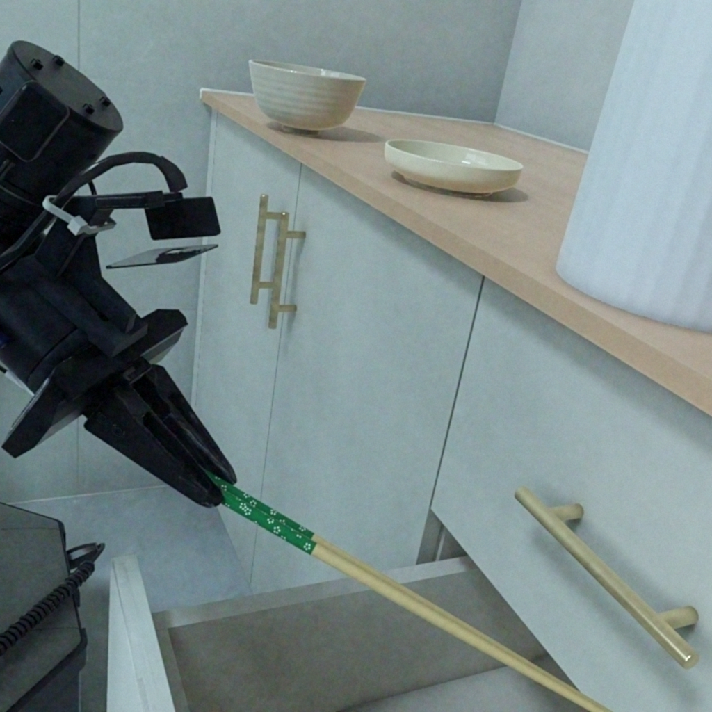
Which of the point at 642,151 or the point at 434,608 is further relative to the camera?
the point at 642,151

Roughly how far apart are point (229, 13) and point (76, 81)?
37.87 inches

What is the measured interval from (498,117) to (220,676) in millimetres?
1221

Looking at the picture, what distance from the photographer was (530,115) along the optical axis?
1.386 metres

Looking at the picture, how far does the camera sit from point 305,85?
0.860 m

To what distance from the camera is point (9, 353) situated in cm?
34.1

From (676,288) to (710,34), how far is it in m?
0.135

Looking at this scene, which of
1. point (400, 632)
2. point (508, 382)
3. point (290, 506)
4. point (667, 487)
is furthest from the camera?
point (290, 506)

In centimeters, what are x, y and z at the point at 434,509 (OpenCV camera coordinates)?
(6.8, 13.3, 63.8)

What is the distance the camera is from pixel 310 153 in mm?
812

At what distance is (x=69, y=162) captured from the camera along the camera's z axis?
0.329 m

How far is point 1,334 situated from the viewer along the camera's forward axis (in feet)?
1.100

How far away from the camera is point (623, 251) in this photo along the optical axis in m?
0.438

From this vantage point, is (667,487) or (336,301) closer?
(667,487)

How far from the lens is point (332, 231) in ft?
2.676

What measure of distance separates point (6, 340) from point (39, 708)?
0.635 m

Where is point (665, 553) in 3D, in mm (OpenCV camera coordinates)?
(174, 111, 413)
